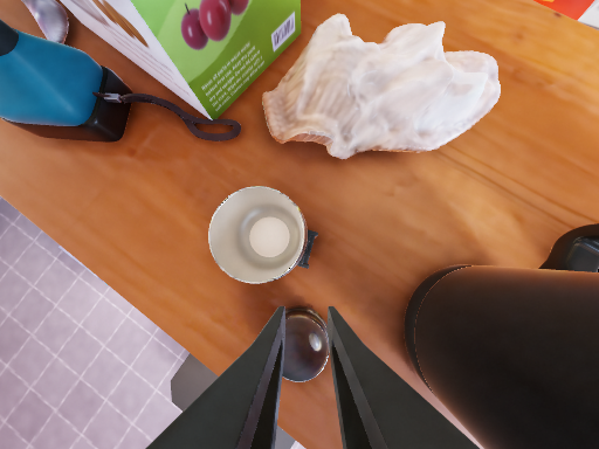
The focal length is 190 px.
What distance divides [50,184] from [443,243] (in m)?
0.443

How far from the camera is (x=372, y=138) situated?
18.7 centimetres

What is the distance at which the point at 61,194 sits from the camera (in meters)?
0.215

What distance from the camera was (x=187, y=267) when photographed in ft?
0.654

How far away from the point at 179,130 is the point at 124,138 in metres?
0.066

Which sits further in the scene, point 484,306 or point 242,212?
point 242,212

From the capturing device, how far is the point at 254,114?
226mm

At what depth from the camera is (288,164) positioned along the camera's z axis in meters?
0.215

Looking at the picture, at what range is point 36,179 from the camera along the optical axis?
0.716ft

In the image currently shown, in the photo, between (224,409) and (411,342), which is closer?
(224,409)

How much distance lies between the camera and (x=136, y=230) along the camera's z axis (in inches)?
8.13

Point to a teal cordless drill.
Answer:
[50, 101]

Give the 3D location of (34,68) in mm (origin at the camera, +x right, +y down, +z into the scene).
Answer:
(-223, -131, 158)

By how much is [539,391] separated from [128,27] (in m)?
0.343

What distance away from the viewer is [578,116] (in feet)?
0.712

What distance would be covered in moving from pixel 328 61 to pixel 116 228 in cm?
26.5

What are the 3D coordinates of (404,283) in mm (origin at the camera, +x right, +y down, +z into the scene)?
(107, 60, 193)

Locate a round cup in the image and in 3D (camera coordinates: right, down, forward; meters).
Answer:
[262,244], at (-0.037, 0.020, 0.188)

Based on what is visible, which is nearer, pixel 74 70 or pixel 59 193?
pixel 74 70
